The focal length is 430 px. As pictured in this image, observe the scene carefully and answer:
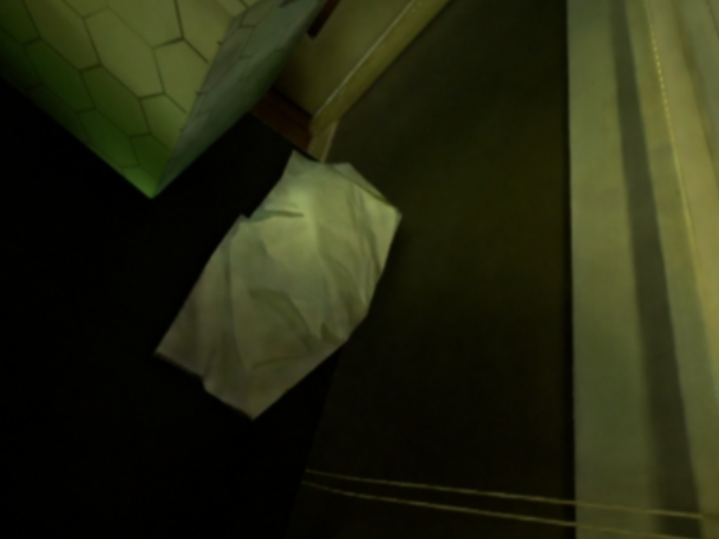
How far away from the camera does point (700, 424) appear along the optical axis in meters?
0.175

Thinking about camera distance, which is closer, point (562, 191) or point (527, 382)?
point (527, 382)

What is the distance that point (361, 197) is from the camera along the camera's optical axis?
0.343 meters

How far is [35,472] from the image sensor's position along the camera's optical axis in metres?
0.188

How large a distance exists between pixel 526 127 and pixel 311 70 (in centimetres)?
82.0

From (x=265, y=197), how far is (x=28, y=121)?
0.133 metres

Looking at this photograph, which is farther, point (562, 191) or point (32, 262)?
point (562, 191)

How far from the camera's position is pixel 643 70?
0.962 ft

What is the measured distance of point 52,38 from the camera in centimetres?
16.0

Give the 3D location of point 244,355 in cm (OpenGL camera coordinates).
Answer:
(-6.7, -5.1, -25.1)

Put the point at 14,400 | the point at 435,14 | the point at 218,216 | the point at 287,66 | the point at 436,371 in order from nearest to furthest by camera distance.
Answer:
1. the point at 14,400
2. the point at 218,216
3. the point at 436,371
4. the point at 435,14
5. the point at 287,66

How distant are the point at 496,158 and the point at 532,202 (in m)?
0.101

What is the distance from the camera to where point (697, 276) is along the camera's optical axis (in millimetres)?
203

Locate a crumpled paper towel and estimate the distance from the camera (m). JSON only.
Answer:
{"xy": [329, 244], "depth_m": 0.298}

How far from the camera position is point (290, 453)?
0.254 meters

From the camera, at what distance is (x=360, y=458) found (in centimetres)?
41.1

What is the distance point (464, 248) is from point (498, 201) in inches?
2.23

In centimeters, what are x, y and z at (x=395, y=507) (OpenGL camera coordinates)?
(2.9, -19.2, -34.5)
